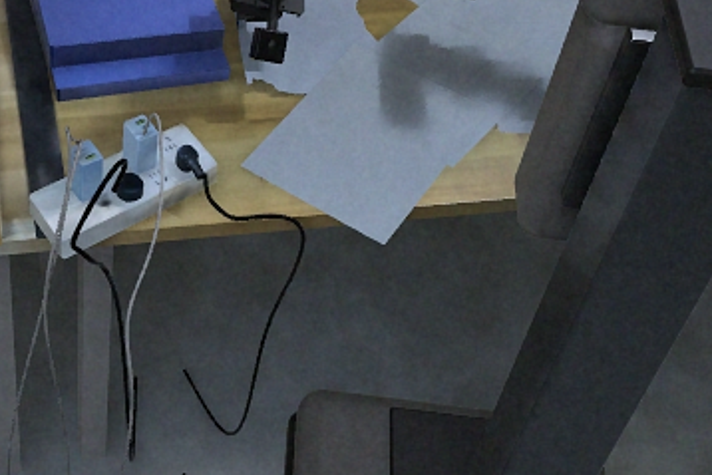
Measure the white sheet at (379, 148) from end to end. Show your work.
Physical size ~ 21.3 cm
Edge pixels: (306, 93), (429, 186)
Size in pixels = sqrt((429 - 306)**2 + (186 - 93)**2) = 154 px
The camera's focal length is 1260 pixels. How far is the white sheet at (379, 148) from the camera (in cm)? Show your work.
Distance = focal length * physical size / size in pixels = 1260 * 21.3 / 154 = 174.3 cm
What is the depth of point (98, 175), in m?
1.48
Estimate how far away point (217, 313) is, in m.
2.31
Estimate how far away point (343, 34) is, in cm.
178.9
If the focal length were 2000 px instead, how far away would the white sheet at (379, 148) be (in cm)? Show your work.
Distance = focal length * physical size / size in pixels = 2000 * 21.3 / 154 = 276.6 cm
